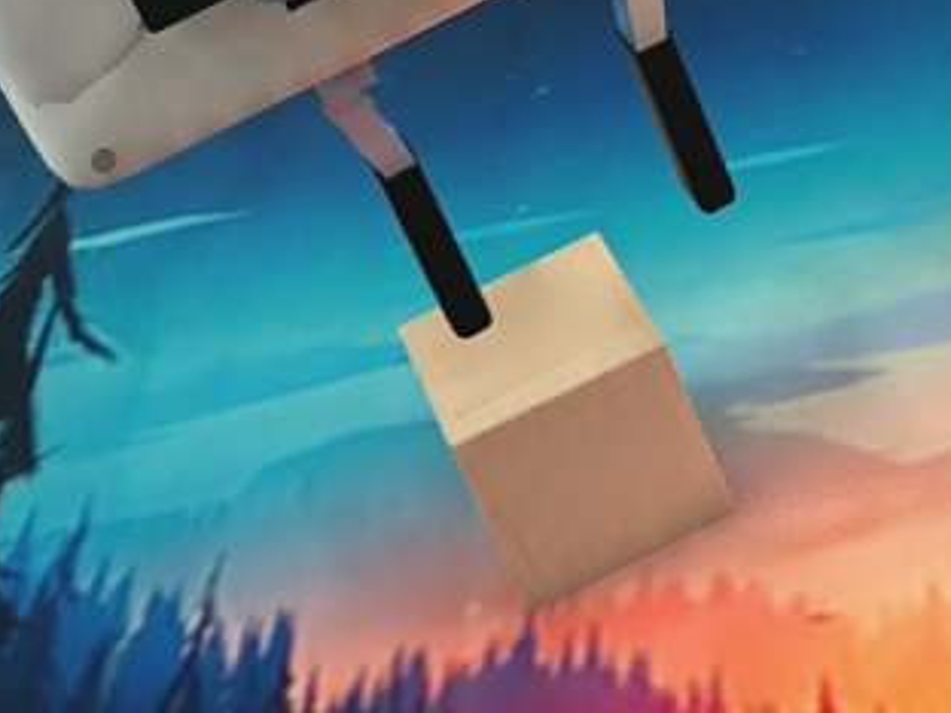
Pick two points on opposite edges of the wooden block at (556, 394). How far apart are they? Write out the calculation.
Physical size ≈ 8.1 cm
Opposite edges: (499, 280), (640, 560)
Size in pixels = √((640 - 499)² + (560 - 280)²) = 313 px
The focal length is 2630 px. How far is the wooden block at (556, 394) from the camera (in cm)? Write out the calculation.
Depth = focal length × physical size / size in pixels = 2630 × 8.1 / 313 = 68.1 cm
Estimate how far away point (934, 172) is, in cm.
77.1
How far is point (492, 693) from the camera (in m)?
0.652
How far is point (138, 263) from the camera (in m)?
0.878
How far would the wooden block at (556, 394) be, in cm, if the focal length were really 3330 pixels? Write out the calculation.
Depth = focal length × physical size / size in pixels = 3330 × 8.1 / 313 = 86.2 cm
